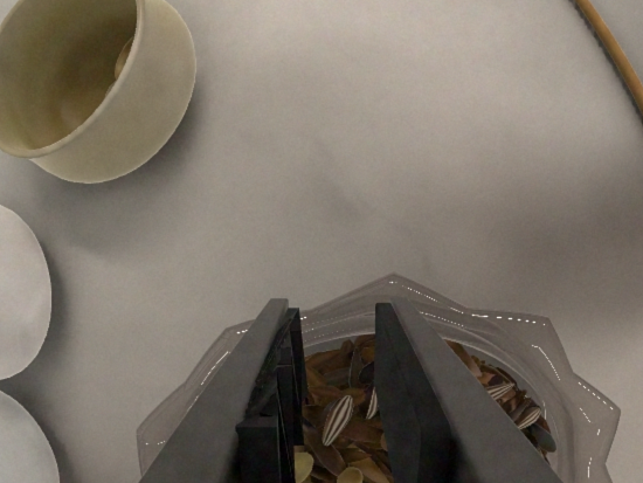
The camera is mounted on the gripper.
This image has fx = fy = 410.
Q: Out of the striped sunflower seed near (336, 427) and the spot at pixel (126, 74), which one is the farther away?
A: the striped sunflower seed near (336, 427)
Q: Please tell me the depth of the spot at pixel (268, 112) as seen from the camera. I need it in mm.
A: 154 mm
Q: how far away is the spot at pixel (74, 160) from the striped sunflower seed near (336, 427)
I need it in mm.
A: 122 mm
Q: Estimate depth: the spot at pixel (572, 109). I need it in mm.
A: 149 mm
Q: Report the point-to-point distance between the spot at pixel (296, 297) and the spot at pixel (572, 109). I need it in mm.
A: 142 mm
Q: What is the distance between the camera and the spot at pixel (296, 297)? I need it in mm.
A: 155 mm
